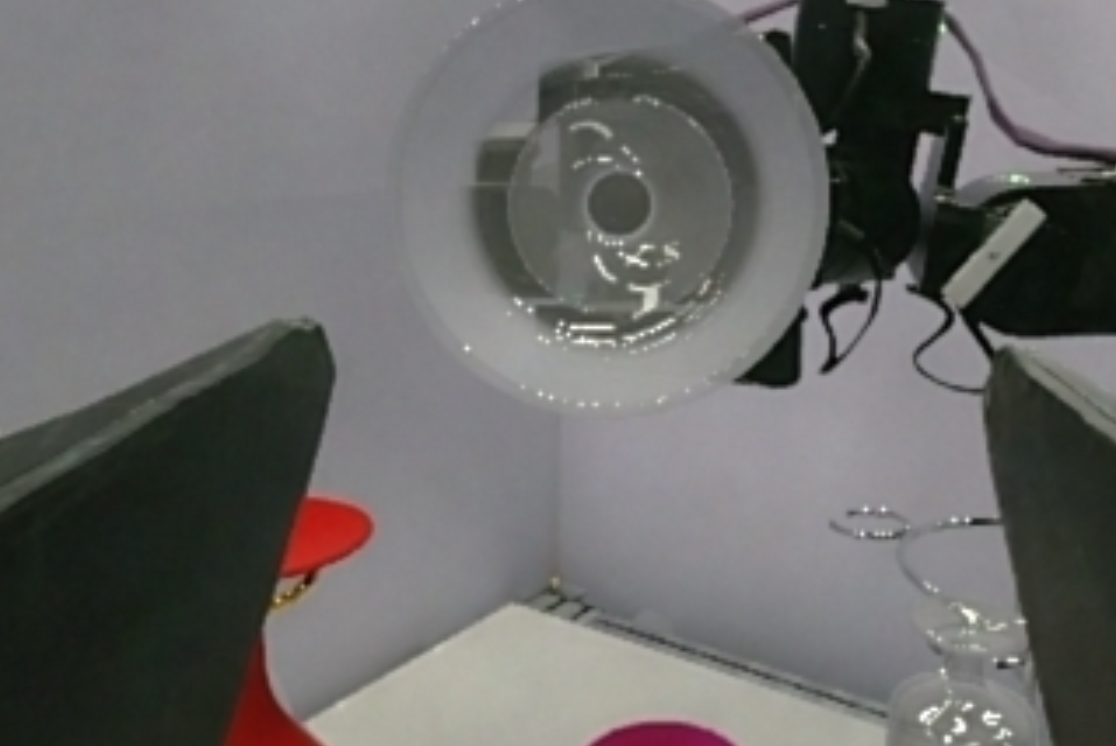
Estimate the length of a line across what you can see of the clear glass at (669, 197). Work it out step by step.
Real size ≈ 6.8 cm
Edge pixels: (385, 197), (828, 197)
Size in pixels = 828 − 385 = 443 px
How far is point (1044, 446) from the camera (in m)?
0.127
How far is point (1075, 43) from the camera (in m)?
0.825
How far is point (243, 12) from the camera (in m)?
0.753
